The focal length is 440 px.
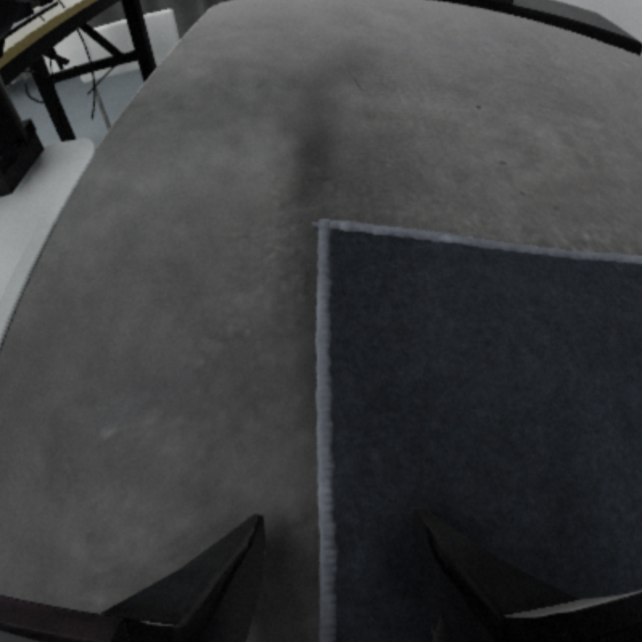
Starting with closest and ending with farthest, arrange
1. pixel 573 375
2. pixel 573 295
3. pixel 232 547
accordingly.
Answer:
pixel 232 547 → pixel 573 375 → pixel 573 295

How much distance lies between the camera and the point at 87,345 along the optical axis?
163 mm

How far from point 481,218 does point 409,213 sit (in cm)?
3.5

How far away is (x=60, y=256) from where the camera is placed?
0.646ft

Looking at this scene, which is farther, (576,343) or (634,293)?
(634,293)

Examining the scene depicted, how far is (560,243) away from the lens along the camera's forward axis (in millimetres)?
190

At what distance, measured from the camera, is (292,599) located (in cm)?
10.7

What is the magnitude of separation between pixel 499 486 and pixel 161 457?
0.11 meters

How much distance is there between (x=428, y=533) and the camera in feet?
0.31

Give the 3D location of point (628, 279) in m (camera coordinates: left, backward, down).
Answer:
(-0.144, -0.173, -0.025)

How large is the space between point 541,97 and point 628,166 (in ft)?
0.31

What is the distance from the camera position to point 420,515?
0.11 m

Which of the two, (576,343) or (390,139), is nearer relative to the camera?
(576,343)

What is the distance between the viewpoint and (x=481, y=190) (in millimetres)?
212

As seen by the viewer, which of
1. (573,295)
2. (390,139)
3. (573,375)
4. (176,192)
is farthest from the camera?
(390,139)

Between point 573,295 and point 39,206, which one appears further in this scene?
point 39,206

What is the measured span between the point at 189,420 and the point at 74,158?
0.22 meters

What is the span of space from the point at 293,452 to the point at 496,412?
68 millimetres

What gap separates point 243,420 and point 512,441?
0.09 m

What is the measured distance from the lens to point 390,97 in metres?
0.28

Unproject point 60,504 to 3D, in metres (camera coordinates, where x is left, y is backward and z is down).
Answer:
(0.091, -0.124, 0.060)

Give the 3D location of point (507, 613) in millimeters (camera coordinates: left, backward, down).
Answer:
(-32, -58, 48)

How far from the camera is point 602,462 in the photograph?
11.9cm
